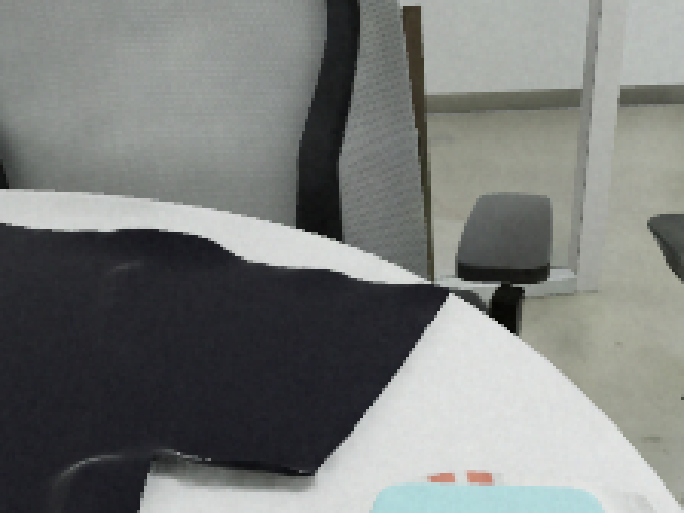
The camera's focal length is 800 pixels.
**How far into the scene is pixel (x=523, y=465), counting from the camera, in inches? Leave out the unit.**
13.7

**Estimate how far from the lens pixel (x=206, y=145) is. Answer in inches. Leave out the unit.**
26.0

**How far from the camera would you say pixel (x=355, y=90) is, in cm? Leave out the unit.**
59.5

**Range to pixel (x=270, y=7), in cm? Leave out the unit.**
57.9

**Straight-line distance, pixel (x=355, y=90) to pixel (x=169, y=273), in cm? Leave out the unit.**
19.0

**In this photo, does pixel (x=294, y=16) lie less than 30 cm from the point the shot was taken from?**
nope

